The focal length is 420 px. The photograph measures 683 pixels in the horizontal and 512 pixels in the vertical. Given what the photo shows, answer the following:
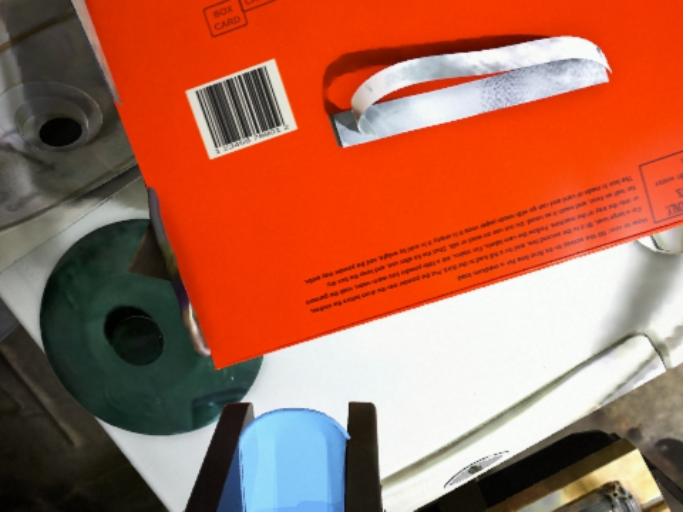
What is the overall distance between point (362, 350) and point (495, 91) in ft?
1.146

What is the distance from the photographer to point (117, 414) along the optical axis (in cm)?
47.6

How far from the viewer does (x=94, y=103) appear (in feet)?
1.144

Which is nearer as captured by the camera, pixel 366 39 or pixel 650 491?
pixel 366 39

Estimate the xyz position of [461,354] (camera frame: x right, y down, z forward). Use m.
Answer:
(0.135, 0.110, 0.462)

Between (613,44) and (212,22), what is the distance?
0.157 meters

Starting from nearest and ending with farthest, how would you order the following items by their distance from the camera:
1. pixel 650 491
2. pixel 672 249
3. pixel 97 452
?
pixel 672 249 < pixel 650 491 < pixel 97 452

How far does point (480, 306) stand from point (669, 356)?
27.8cm

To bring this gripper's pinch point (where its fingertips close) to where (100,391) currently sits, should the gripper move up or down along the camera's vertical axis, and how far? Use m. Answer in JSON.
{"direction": "down", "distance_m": 0.105}

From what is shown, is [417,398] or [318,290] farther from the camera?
[417,398]

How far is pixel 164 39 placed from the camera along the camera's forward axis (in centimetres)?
16.9

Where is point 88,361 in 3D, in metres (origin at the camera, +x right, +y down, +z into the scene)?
(-0.272, 0.114, 0.461)

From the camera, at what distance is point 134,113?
174 mm

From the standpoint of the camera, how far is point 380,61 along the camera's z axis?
0.166 metres

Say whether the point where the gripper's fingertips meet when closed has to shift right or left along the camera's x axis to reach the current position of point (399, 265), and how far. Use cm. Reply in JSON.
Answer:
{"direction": "right", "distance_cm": 3.4}

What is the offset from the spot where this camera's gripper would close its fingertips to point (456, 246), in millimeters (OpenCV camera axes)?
(58, -48, 68)

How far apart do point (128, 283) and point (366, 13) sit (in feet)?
1.269

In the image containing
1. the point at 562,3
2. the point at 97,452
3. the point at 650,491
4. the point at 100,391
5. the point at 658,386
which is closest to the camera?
the point at 562,3

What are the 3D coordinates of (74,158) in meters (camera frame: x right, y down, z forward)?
(-0.241, -0.088, 0.387)

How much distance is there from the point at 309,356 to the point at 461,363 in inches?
6.71

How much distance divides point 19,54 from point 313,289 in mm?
285

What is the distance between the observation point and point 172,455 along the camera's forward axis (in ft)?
1.615

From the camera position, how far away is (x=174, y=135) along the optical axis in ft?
0.573

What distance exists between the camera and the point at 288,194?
0.576 feet

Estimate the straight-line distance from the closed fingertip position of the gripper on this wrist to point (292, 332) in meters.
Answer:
0.079

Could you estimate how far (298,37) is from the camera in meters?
0.166

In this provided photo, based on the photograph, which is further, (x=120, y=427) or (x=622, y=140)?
(x=120, y=427)
